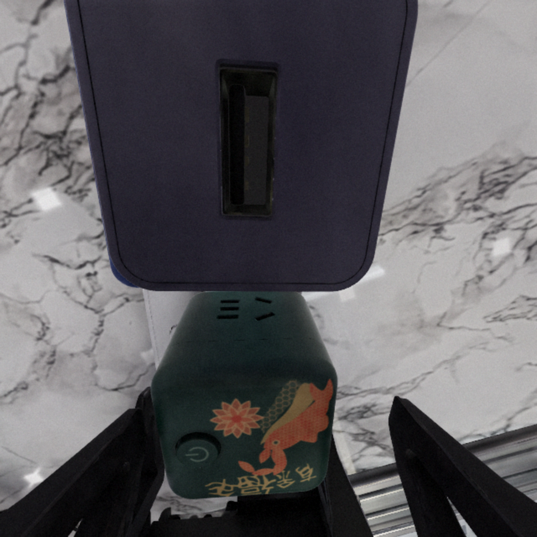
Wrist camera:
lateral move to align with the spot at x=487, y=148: Right: 12.1 centimetres.
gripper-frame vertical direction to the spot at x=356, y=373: Down.
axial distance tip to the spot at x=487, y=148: 9.1 centimetres.
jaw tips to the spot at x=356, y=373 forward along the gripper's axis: 7.8 centimetres.
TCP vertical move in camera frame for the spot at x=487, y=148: Up.
